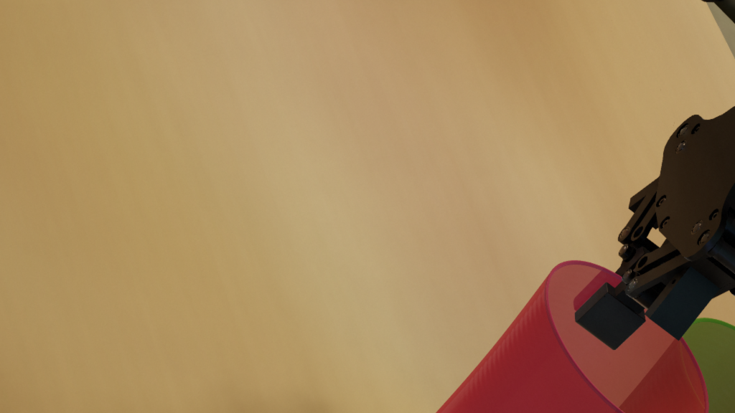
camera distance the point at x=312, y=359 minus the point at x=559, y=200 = -19.7 cm
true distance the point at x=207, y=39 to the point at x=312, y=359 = 15.7 cm
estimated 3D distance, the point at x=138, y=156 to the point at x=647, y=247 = 18.4 cm
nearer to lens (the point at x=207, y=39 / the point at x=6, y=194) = The point at x=6, y=194
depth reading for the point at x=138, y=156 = 101.9 cm
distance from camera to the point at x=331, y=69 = 115.0 cm
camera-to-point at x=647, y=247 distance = 101.1 cm
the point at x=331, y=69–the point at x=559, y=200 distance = 12.3 cm
